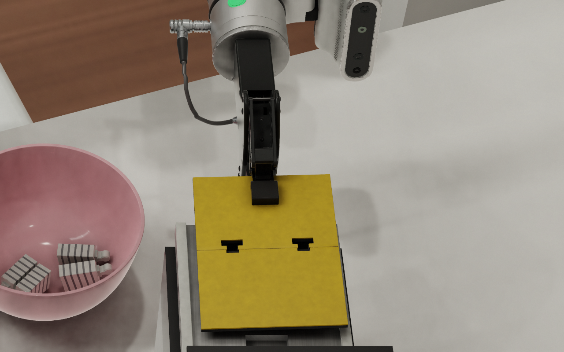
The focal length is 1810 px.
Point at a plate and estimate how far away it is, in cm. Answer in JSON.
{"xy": [265, 286], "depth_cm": 119.9}
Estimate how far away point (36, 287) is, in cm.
137.5
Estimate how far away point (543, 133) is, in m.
1.577
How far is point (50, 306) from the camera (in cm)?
132.4
